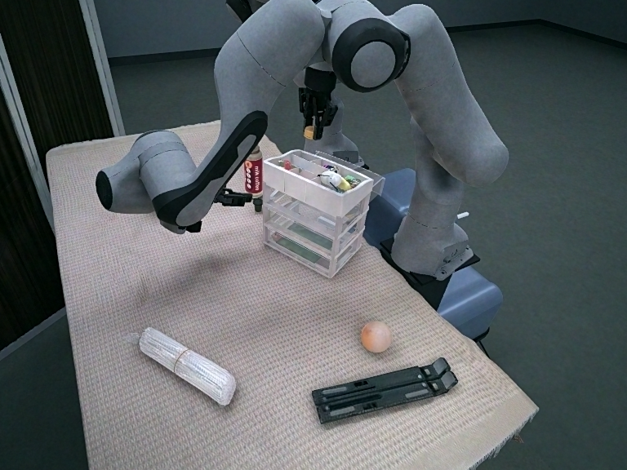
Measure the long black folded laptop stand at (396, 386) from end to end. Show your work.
Actual size ≈ 27.6 cm
Opposite edges: (315, 408), (453, 372)
Apparent size = √((453 − 315)² + (408 − 372)²) = 143 px
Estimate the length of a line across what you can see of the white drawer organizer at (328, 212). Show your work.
Actual size ≈ 29.3 cm
Opposite edges: (290, 257), (331, 155)
Apparent size = √((331 − 290)² + (257 − 155)²) = 110 px
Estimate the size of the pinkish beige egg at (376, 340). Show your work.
Actual size ≈ 6.1 cm
Opposite edges: (376, 320), (376, 352)
Apparent size = 352 − 320 = 32 px
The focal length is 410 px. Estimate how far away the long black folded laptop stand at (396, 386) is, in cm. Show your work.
Depth = focal length × actual size ÷ apparent size = 410 × 27.6 ÷ 143 = 79.1 cm
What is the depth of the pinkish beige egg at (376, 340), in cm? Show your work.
Depth = focal length × actual size ÷ apparent size = 410 × 6.1 ÷ 32 = 78.2 cm
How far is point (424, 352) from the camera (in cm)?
84.3
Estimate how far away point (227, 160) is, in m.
0.656
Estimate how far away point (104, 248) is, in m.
1.005
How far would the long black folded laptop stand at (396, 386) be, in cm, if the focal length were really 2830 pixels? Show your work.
Depth = focal length × actual size ÷ apparent size = 2830 × 27.6 ÷ 143 = 546.2 cm
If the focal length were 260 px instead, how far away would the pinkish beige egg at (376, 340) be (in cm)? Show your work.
Depth = focal length × actual size ÷ apparent size = 260 × 6.1 ÷ 32 = 49.6 cm
